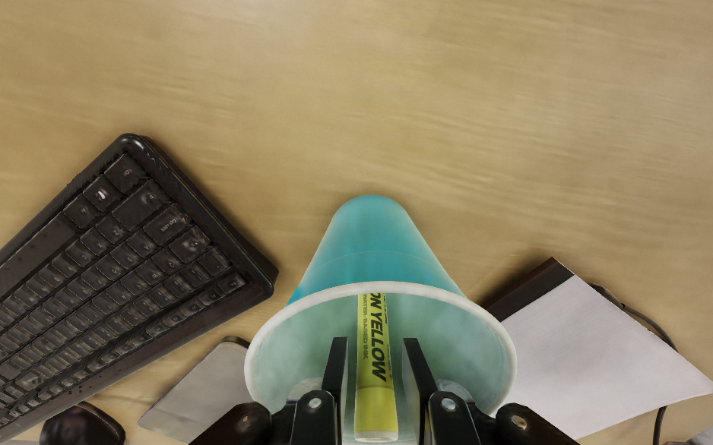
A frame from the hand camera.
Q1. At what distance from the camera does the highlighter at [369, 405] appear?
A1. 0.103 meters

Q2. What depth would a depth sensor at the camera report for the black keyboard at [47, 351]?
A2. 0.226 meters

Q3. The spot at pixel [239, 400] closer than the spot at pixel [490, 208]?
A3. no

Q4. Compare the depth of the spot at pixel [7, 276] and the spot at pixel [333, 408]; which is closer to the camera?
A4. the spot at pixel [333, 408]

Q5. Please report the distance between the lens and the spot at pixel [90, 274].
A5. 0.190 meters

